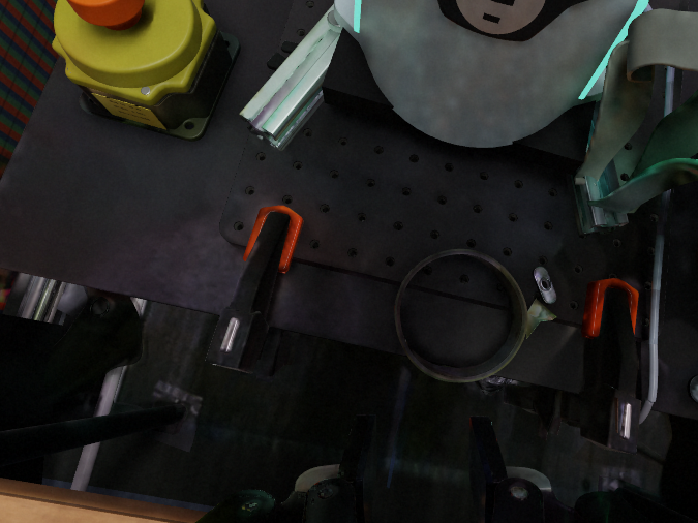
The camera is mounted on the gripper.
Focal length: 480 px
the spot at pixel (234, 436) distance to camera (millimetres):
1121
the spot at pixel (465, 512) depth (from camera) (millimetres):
1052
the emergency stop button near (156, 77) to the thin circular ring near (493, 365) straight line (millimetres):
269
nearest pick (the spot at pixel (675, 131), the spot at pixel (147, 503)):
spot at pixel (675, 131)
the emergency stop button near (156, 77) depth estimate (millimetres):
304
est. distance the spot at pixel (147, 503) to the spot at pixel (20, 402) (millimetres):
876
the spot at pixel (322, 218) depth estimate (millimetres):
324
